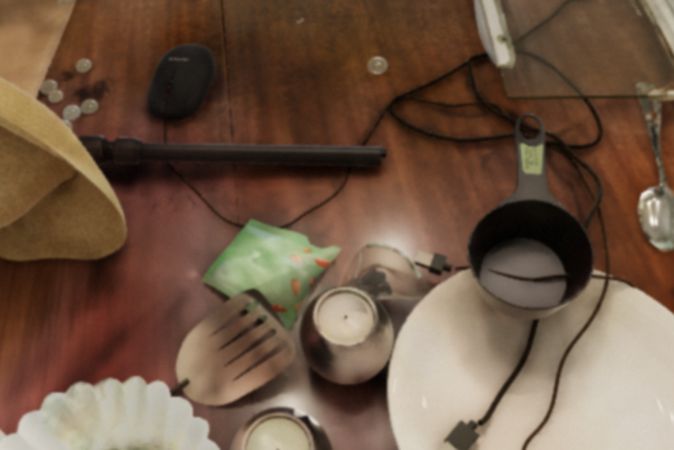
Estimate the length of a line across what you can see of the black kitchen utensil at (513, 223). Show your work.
Actual size ≈ 7.5 cm
Edge pixels: (467, 243), (561, 204)
Apparent size = √((561 − 467)² + (243 − 204)²) = 102 px
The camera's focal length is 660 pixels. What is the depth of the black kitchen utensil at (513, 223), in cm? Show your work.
Depth = focal length × actual size ÷ apparent size = 660 × 7.5 ÷ 102 = 48.5 cm
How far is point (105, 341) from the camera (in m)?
0.539
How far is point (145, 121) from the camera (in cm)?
69.8
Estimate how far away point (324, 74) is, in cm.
71.0
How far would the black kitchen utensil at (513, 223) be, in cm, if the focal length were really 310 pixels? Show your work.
Depth = focal length × actual size ÷ apparent size = 310 × 7.5 ÷ 102 = 22.8 cm
